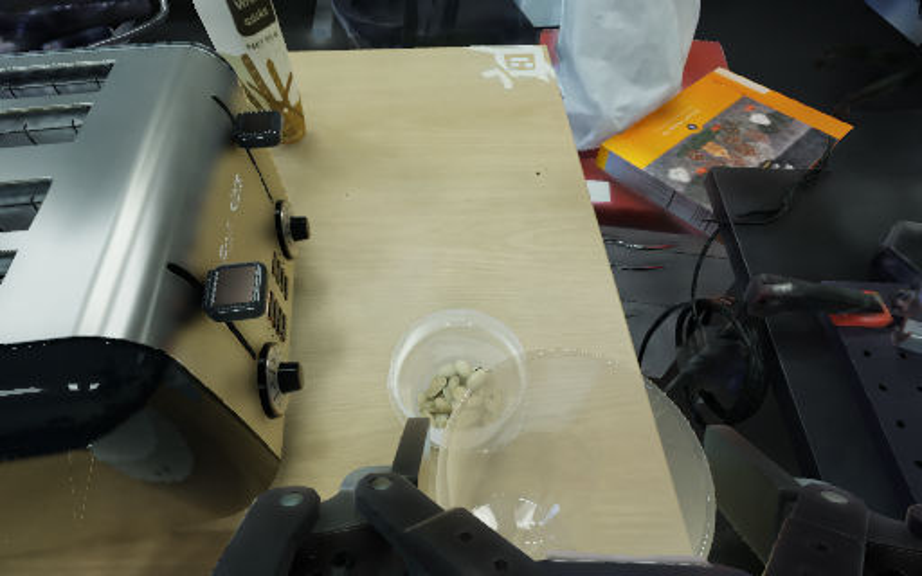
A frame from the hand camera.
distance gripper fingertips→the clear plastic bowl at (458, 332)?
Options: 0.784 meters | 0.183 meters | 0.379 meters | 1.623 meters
0.183 meters
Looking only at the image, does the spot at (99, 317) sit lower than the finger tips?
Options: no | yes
no
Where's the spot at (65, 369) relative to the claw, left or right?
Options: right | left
left
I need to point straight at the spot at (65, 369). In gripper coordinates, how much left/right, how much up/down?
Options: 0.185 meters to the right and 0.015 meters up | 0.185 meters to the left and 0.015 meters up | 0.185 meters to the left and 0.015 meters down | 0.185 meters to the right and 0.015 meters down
0.185 meters to the left and 0.015 meters up
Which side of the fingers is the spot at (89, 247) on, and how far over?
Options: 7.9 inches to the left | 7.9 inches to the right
7.9 inches to the left
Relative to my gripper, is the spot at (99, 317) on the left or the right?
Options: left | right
left
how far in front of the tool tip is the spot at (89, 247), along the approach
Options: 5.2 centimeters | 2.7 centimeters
5.2 centimeters
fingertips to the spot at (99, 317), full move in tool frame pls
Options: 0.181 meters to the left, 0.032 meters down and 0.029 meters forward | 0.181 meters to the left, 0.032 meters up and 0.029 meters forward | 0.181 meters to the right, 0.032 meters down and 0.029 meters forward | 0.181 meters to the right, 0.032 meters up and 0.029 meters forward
0.181 meters to the left, 0.032 meters up and 0.029 meters forward
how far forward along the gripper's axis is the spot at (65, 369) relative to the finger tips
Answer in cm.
1.4 centimeters
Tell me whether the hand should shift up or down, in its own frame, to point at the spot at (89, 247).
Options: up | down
up
